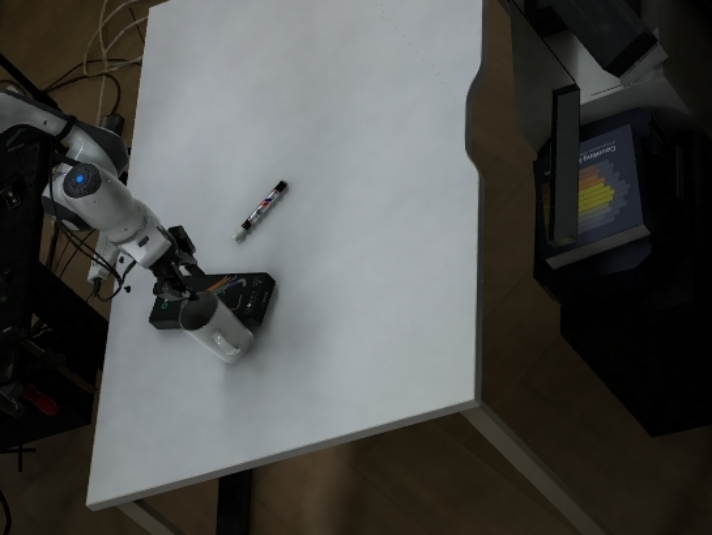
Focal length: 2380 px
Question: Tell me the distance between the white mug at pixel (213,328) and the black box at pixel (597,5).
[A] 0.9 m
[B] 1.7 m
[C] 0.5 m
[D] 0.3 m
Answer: A

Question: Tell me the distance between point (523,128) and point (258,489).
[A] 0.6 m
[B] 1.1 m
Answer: B

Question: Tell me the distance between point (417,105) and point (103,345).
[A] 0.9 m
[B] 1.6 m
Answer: A

